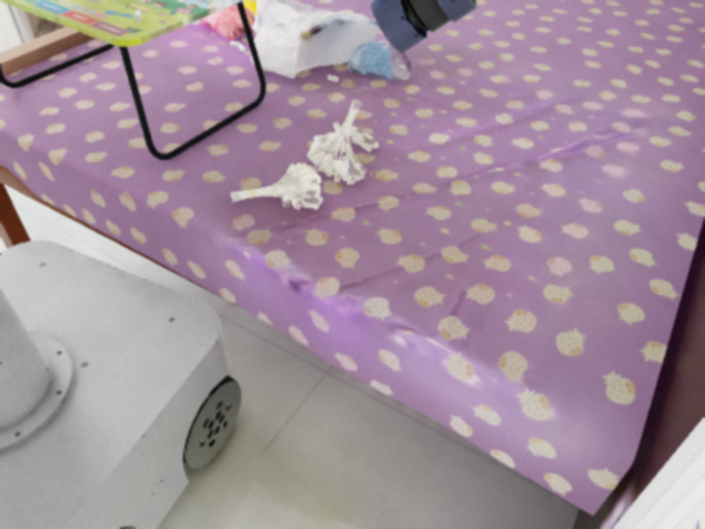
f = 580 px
The z-distance from the camera to the surface at (183, 312) is 1.130m.
The surface at (332, 504) appears at a camera distance of 1.178m.
The surface at (174, 329) appears at a camera distance of 1.098m.
The camera's distance to the surface at (567, 528) comes out to 1.155m.
